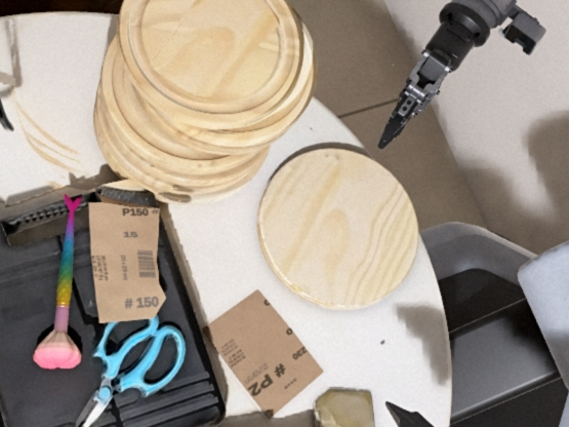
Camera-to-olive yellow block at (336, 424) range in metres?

The olive yellow block at (336, 424) sits about 1.32 m away.

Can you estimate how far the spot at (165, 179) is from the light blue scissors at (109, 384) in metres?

Roughly 0.23 m in a straight line.

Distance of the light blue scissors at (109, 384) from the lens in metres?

1.21 m from the camera.

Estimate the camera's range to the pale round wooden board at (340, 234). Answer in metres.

That's 1.38 m.

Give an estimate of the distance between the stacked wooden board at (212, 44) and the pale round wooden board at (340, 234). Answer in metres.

Around 0.29 m.

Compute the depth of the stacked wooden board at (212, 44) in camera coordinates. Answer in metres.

1.24 m.

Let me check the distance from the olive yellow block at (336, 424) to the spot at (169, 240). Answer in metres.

Best guess: 0.29 m.

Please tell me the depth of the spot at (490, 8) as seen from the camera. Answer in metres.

I'd say 1.40 m.

